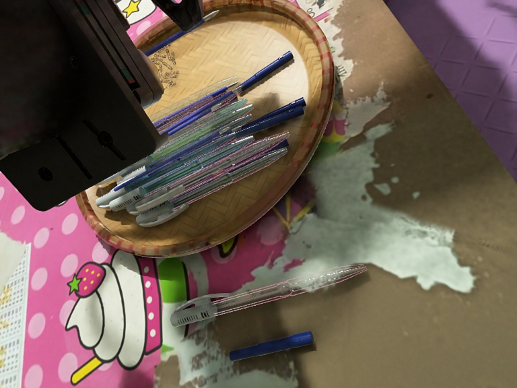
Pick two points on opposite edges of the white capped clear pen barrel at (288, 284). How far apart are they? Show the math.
Real size ~ 14.1 cm
Edge pixels: (171, 316), (365, 265)
Apparent size = sqrt((365 - 171)**2 + (316 - 265)**2) = 201 px
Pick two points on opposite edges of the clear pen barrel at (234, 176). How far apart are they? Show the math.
Real size ~ 14.1 cm
Edge pixels: (139, 224), (287, 150)
Apparent size = sqrt((287 - 139)**2 + (224 - 150)**2) = 165 px
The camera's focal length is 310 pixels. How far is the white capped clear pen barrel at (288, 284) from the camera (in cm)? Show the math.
Distance from the camera = focal length * real size / apparent size = 310 * 14.1 / 201 = 21.7 cm
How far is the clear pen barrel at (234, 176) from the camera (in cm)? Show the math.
Distance from the camera = focal length * real size / apparent size = 310 * 14.1 / 165 = 26.5 cm
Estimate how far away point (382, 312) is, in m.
0.185
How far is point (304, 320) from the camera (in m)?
0.200
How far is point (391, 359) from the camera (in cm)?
17.6
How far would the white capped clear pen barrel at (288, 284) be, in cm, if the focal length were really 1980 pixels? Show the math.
Distance from the camera = focal length * real size / apparent size = 1980 * 14.1 / 201 = 138.9 cm
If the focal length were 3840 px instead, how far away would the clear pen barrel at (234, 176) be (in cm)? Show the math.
Distance from the camera = focal length * real size / apparent size = 3840 * 14.1 / 165 = 328.1 cm
